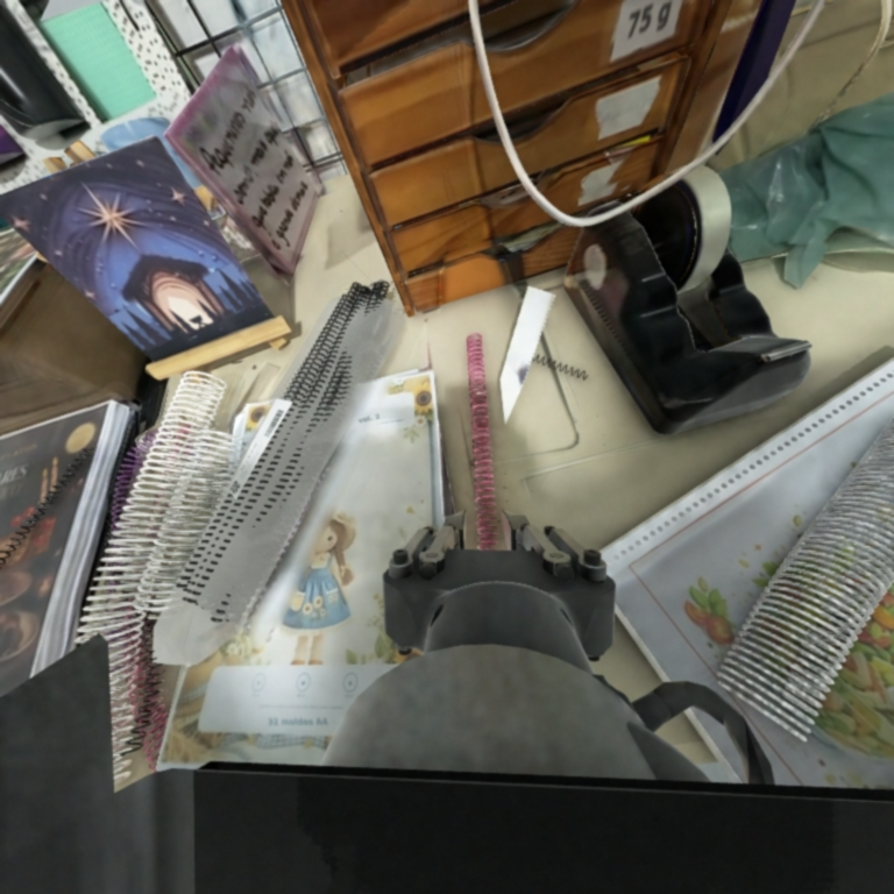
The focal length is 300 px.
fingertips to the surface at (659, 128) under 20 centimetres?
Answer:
Nope.
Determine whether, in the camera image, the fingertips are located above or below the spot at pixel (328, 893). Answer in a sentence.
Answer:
In the camera image, the fingertips are above the spot at pixel (328, 893).
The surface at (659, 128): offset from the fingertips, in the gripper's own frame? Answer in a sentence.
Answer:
The fingertips will meet the surface at (659, 128) after a gripper-frame move of 14.0 centimetres right, 31.0 centimetres up and 4.5 centimetres forward.
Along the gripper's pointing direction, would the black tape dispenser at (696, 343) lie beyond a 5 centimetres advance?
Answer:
Nope.
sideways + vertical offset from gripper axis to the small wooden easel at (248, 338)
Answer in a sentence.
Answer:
The gripper should go 26.7 centimetres left and 16.8 centimetres up.
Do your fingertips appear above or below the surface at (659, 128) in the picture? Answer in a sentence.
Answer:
In the picture, the fingertips are below the surface at (659, 128).
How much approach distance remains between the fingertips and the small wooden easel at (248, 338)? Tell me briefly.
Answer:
10.0 centimetres forward.
